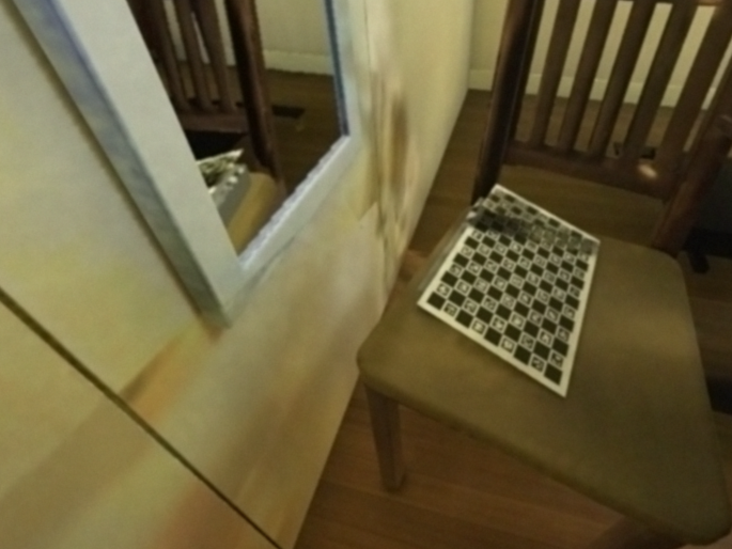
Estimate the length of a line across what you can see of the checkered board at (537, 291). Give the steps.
Physical size ≈ 19.3 cm
Edges: (458, 241), (582, 319)
Apparent size = √((582 − 458)² + (319 − 241)²) = 146 px
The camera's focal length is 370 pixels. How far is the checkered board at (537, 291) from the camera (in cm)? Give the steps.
Distance = focal length × physical size / apparent size = 370 × 19.3 / 146 = 48.9 cm
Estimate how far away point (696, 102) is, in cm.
52.9
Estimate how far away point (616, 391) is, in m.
0.421
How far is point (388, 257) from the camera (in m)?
1.044
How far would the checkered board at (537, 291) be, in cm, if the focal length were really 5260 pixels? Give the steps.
Distance = focal length × physical size / apparent size = 5260 × 19.3 / 146 = 695.3 cm
